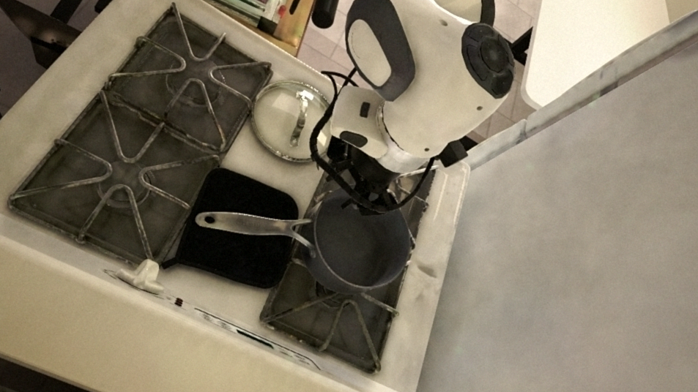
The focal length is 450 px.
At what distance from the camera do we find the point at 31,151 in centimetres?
65.8

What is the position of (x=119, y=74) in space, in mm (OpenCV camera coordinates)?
(-363, -193, 712)

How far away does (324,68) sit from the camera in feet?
6.865

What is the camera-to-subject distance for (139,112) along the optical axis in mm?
737

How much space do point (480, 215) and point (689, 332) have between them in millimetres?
481

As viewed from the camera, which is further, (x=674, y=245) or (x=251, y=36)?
(x=251, y=36)

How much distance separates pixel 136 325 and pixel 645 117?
2.310 feet

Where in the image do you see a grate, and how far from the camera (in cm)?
(138, 40), 75.5 cm

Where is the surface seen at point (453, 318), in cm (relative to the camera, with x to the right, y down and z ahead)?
(19.0, 22.4, 83.7)

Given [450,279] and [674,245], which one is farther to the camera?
[450,279]

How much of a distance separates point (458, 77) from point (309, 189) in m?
0.469

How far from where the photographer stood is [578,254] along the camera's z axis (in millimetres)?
645

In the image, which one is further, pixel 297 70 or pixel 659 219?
pixel 297 70

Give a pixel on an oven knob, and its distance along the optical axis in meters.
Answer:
(142, 278), 0.447 meters

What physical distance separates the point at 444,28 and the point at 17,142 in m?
0.618

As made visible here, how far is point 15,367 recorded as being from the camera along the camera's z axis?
1.281m

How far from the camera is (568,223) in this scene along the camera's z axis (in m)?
0.692

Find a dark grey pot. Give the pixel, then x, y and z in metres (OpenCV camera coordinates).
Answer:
[326,245], at (-0.039, 0.083, 0.765)

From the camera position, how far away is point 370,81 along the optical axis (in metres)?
0.467

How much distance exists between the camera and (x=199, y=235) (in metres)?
0.714
